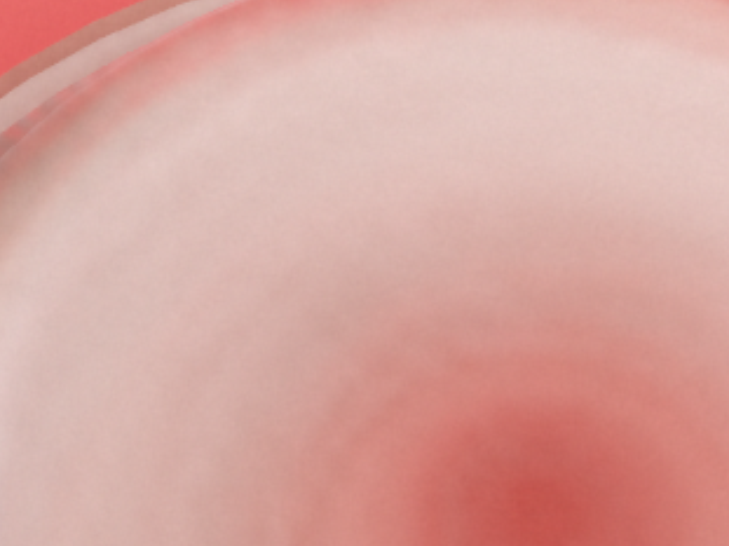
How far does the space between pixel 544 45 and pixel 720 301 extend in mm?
25

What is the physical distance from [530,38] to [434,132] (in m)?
0.011

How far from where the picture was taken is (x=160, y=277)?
0.911 feet

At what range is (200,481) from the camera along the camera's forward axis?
27.2 centimetres

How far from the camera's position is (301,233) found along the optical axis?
27.9cm

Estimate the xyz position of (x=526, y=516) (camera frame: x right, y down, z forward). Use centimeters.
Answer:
(1.2, 1.8, 27.1)

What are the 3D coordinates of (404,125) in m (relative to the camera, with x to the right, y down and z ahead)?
(0.003, -0.011, 0.283)

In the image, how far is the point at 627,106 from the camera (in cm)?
28.4

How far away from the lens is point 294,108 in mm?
283

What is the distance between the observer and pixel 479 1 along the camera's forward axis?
0.288 metres

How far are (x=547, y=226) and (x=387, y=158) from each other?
13 mm

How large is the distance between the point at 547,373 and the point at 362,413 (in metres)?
0.014

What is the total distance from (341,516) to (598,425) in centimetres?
2.1

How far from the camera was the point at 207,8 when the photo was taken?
346mm

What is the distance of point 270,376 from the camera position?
0.275 m

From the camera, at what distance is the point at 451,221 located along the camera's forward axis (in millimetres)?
280

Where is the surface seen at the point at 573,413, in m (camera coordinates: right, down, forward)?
(0.016, 0.010, 0.274)
